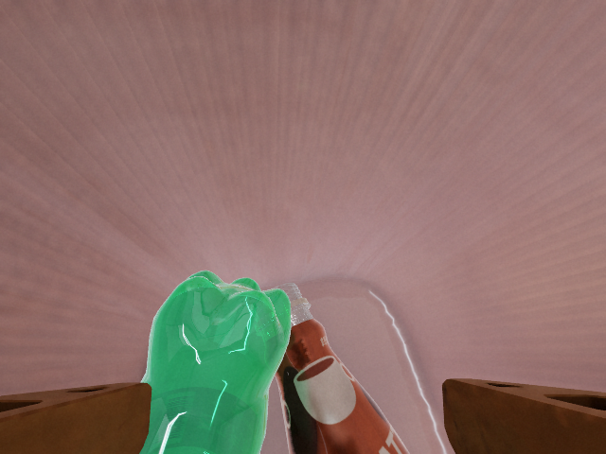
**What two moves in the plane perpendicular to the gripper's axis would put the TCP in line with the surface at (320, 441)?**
0.009 m right, 0.045 m down

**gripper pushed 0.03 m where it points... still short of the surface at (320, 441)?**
Yes

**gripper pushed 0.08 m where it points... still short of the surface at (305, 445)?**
No

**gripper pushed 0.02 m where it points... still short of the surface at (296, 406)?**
Yes

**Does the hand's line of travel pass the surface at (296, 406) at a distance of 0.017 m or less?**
No

